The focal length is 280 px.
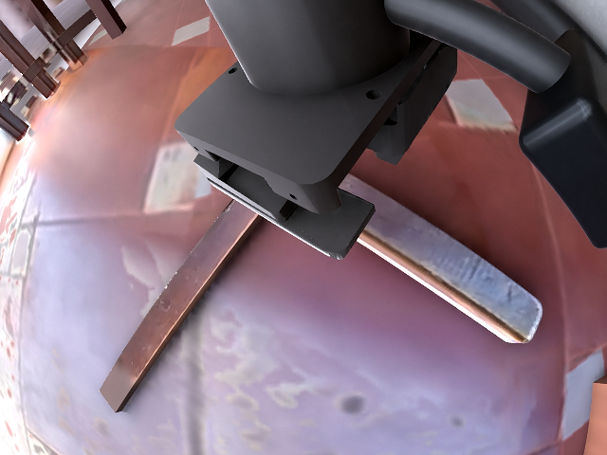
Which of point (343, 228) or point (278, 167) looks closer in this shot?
point (278, 167)

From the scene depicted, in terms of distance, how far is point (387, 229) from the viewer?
176mm

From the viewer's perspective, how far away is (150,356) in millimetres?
178

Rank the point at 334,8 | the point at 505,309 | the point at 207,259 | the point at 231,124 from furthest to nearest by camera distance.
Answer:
the point at 207,259 > the point at 505,309 > the point at 231,124 > the point at 334,8

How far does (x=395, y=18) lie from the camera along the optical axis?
0.164 ft

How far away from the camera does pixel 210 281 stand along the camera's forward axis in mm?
196

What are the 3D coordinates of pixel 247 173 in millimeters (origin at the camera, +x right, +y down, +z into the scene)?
(-20, -19, 93)

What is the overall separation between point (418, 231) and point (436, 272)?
3.0 centimetres

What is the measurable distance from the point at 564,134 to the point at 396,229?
0.474ft

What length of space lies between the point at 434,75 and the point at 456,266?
0.404 ft

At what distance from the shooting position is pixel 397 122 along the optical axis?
0.071 m

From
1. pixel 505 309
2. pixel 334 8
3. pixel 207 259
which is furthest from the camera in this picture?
pixel 207 259

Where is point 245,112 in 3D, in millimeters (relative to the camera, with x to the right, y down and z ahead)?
(-17, -33, 73)

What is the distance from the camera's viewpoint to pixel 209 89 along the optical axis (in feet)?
0.286

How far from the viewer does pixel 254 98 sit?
0.246 ft

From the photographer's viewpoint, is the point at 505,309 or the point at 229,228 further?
the point at 229,228

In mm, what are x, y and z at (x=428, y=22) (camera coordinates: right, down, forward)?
(28, -46, 45)

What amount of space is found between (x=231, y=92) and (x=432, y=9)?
65 millimetres

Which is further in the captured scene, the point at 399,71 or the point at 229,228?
the point at 229,228

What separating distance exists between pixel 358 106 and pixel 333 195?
0.075ft

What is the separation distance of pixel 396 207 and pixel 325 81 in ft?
0.433

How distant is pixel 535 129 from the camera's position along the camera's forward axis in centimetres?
3.9

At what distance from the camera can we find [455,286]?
156mm
